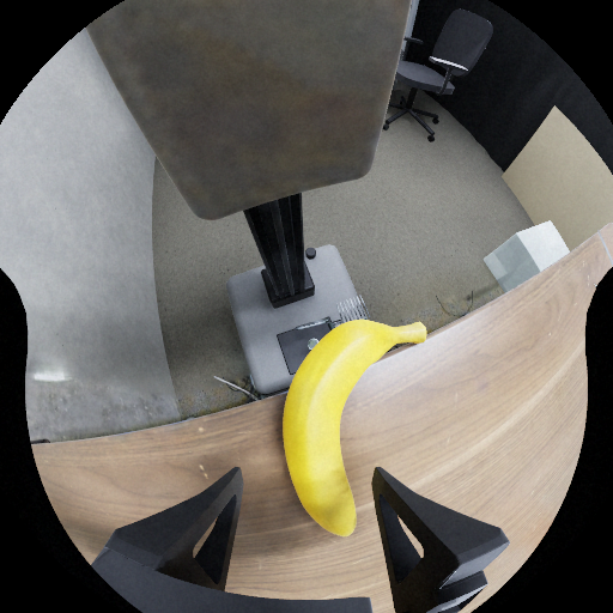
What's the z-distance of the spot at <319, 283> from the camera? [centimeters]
Approximately 90.5 cm.
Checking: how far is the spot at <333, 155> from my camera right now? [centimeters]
The spot at <333, 155> sits about 15.9 cm away.
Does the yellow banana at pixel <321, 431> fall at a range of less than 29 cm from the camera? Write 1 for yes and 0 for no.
1
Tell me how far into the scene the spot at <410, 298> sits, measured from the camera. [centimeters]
About 109.2 cm.
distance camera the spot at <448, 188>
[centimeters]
Roughly 128.6 cm from the viewpoint.
